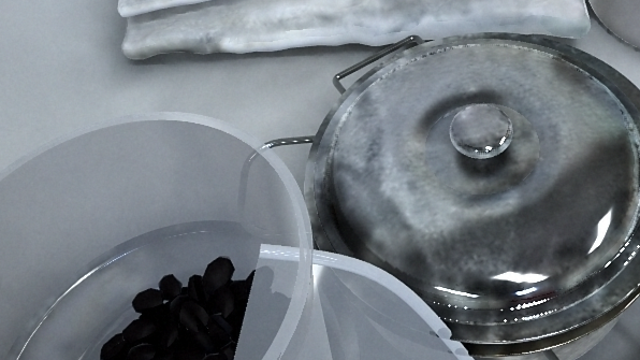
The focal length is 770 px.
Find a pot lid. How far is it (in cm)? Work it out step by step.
Location: (551, 163)
Endpoints: (354, 90), (628, 264)
Size in pixels = sqrt((628 - 354)**2 + (264 - 90)**2) = 325 px
Real size ~ 8.9 cm
Depth = focal length * real size / size in pixels = 770 * 8.9 / 325 = 21.1 cm
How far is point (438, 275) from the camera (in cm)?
18.4
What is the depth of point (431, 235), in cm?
18.9
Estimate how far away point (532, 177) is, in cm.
19.6
